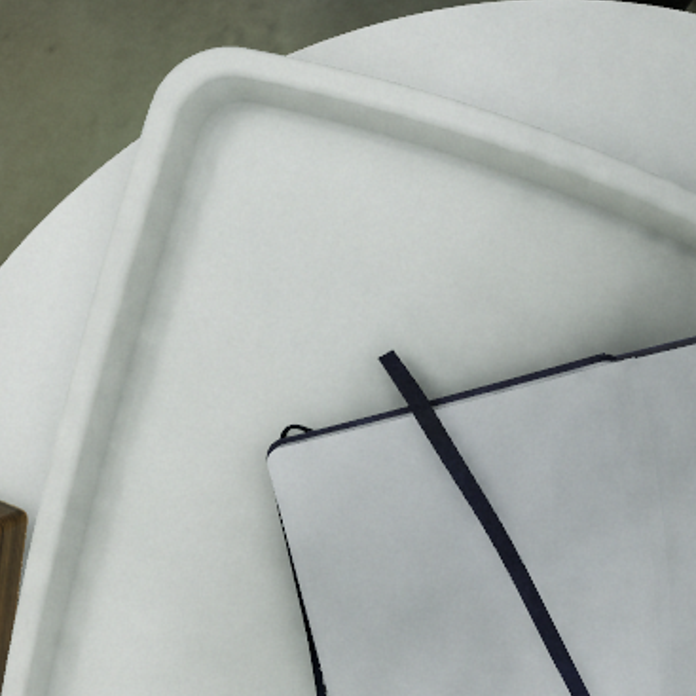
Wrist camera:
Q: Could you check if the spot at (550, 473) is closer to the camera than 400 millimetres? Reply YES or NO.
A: YES
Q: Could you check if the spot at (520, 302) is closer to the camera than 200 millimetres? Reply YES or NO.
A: NO
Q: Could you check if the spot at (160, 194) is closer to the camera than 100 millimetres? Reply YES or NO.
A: NO
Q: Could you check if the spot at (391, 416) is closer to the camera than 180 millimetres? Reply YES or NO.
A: NO
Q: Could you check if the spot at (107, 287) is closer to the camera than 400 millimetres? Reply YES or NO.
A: YES
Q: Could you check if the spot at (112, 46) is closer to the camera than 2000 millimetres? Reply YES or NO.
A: YES
